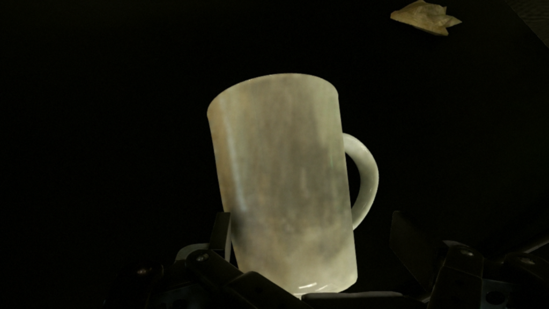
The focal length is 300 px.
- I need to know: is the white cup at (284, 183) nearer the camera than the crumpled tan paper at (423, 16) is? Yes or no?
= Yes
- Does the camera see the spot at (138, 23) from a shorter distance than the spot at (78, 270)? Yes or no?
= No
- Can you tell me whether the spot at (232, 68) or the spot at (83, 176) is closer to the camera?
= spot at (83, 176)
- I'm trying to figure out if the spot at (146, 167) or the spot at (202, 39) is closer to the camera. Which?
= spot at (146, 167)
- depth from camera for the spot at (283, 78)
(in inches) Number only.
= 6.0
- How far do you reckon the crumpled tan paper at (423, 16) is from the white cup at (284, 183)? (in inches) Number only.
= 10.3
